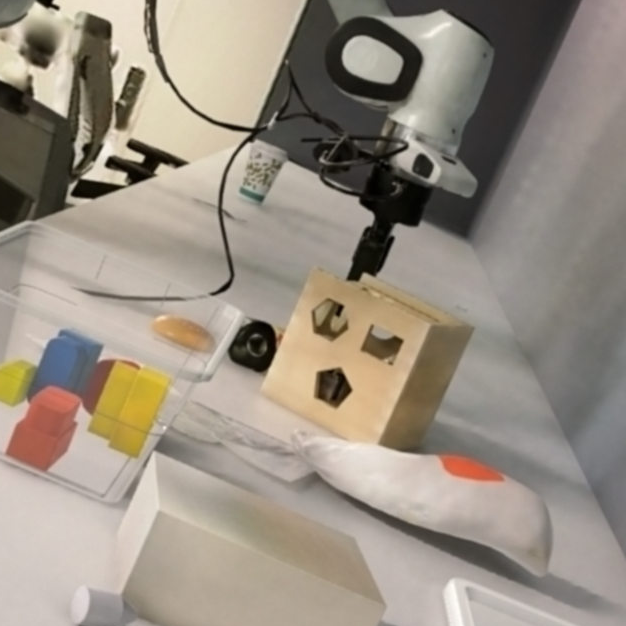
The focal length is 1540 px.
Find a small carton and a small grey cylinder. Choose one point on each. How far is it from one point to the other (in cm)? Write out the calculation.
Small carton: at (174, 577), depth: about 89.4 cm
Small grey cylinder: at (92, 600), depth: about 84.8 cm
Gap across the image: about 4.3 cm
Depth gap = 89.4 - 84.8 = 4.6 cm
Total distance = sqrt(gap across the image^2 + depth gap^2) = sqrt(4.3^2 + 4.6^2) = 6.3 cm
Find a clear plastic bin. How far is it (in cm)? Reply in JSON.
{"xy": [28, 314], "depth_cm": 102.2}
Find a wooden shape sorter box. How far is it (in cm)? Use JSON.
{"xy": [421, 382], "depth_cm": 155.6}
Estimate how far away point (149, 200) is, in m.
2.639
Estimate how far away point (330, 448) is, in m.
1.334
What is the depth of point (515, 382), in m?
2.365
